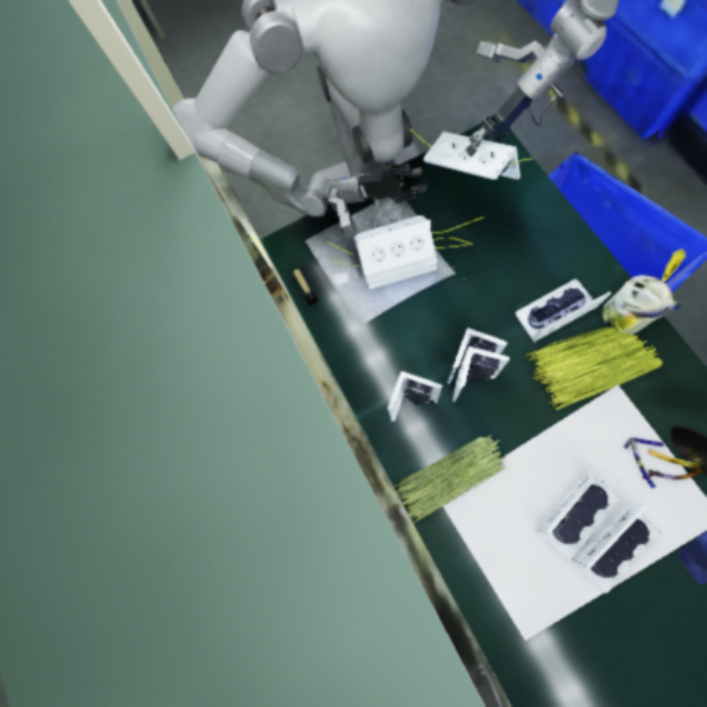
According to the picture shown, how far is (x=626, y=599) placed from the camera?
3.053ft

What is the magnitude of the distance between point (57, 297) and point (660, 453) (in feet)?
3.933

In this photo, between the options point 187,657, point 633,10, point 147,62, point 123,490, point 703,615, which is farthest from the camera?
point 633,10

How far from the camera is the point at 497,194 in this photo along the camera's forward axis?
1.233 m

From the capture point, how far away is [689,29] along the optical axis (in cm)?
164.2

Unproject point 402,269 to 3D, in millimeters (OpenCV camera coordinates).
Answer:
(124, -211, 1140)

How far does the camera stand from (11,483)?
595 mm

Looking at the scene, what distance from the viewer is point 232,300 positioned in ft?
2.078

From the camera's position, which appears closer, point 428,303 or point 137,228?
point 137,228

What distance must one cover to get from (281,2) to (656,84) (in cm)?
175.0

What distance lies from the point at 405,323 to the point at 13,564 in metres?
0.884

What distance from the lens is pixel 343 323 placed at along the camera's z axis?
3.867ft

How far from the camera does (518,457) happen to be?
3.384 ft

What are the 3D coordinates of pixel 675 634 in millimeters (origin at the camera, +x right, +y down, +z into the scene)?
(646, 563, 904)

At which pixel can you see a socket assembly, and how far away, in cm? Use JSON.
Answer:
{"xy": [532, 319], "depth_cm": 110.0}

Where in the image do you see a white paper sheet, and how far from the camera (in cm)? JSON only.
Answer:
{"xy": [593, 434], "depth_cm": 102.7}

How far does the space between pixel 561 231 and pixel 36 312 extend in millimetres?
1164

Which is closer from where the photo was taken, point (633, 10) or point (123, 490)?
point (123, 490)

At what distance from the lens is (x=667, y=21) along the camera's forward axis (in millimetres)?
1698
